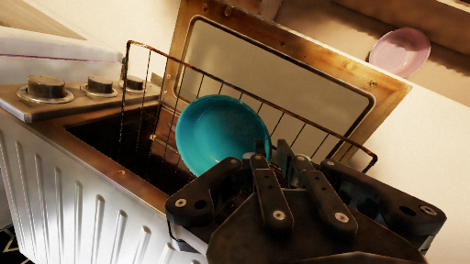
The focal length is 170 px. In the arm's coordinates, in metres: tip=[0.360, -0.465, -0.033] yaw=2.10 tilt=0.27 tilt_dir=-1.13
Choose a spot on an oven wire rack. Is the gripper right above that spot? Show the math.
Oven wire rack: at (270, 104)
Where the gripper would land: (268, 146)
Offset right in the image: about -0.004 m
Offset up in the image: about 0.038 m
Image right, in the arm's axes = (cos(yaw), sin(yaw)) = (cos(2.10), sin(2.10)) = (-0.505, 0.863)
Image up, in the arm's axes = (-sin(yaw), cos(yaw)) = (-0.863, -0.505)
Move = offset right * image right + offset up * image up = -0.004 * (-0.505, 0.863) + 0.038 * (-0.863, -0.505) = (-0.031, -0.023) m
Target = tip + move = (0.360, -0.465) + (-0.031, -0.023) = (0.329, -0.488) m
Length of the move = sqrt((-0.031)^2 + (-0.023)^2) = 0.039 m
Lined up (within 0.02 m)? 0.039 >= 0.02, so no
